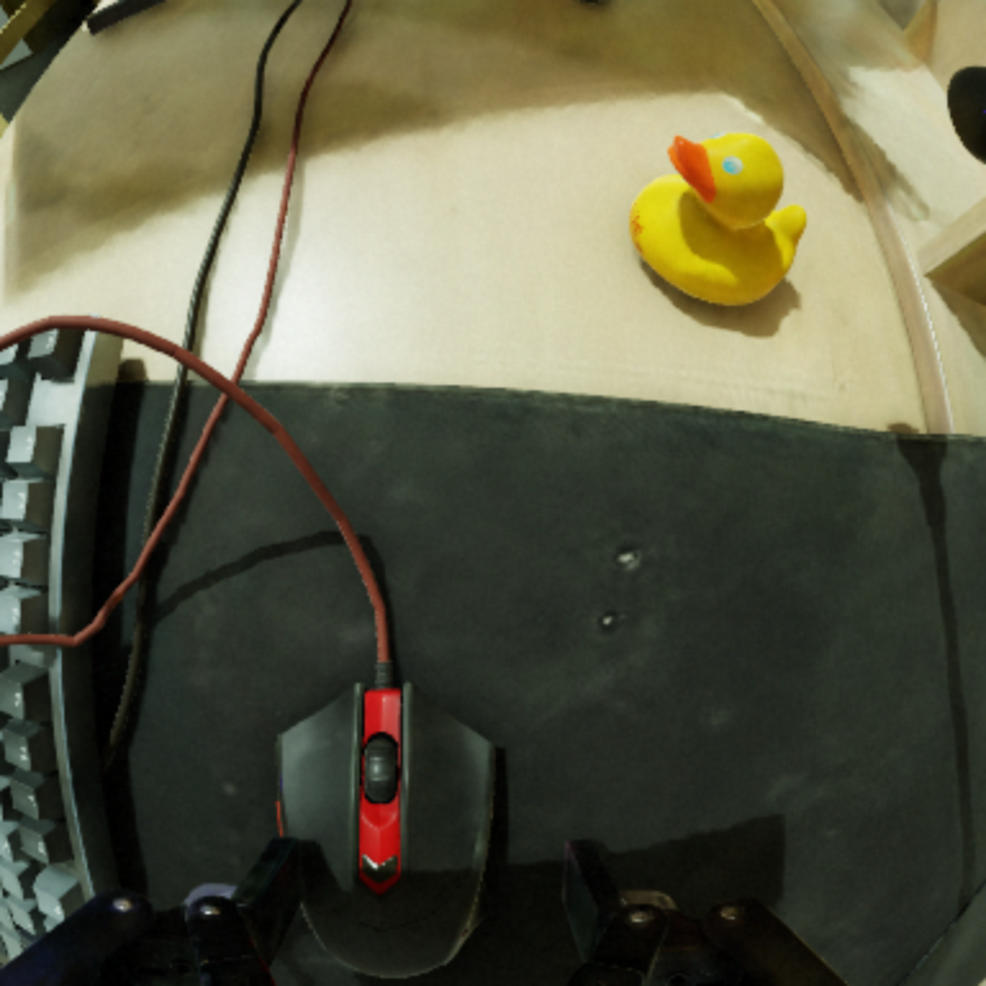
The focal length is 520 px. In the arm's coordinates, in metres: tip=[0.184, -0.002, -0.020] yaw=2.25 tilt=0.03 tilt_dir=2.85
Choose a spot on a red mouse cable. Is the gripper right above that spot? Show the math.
Red mouse cable: pixel (163, 525)
Where the gripper would land: (433, 813)
Offset right in the picture ≈ -0.094 m
Offset up in the picture ≈ 0.098 m
Picture right, in the arm's axes = (cos(yaw), sin(yaw)) = (cos(2.25), sin(2.25)) = (-0.628, 0.778)
Picture up, in the arm's axes = (-sin(yaw), cos(yaw)) = (-0.778, -0.628)
Move = offset right · picture right + offset up · picture up = -0.094 · (-0.628, 0.778) + 0.098 · (-0.778, -0.628) = (-0.017, -0.135) m
New position = tip + move = (0.184, -0.002) + (-0.017, -0.135) = (0.167, -0.137) m
Distance to move = √((-0.017)² + (-0.135)²) = 0.136 m
Lined up (within 0.02 m)? 0.136 ≥ 0.02, so no
